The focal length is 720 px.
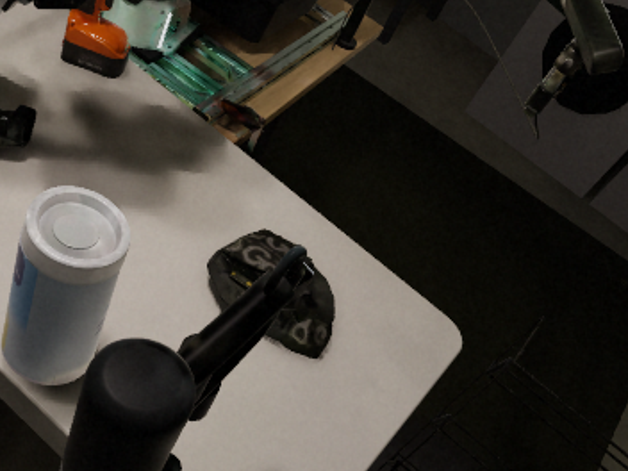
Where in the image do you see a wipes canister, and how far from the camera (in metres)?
(43, 307), 0.703 metres

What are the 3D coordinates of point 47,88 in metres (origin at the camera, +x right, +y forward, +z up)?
(-0.430, 1.164, 0.234)

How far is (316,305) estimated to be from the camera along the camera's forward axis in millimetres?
1039

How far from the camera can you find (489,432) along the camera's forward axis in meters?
2.271

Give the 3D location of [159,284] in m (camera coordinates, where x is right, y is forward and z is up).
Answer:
(-0.212, 0.972, -0.067)

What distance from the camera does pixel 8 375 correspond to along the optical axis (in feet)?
2.559

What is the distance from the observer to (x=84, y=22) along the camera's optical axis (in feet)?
3.951

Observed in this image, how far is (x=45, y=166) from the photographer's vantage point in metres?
1.039

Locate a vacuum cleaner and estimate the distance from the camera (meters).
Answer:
(122,395), 0.475 meters

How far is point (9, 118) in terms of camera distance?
99.2 centimetres

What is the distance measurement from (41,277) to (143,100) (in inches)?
24.66

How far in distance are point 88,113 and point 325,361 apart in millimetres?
553

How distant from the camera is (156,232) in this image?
1039mm

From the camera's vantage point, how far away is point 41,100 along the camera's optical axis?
3.731ft
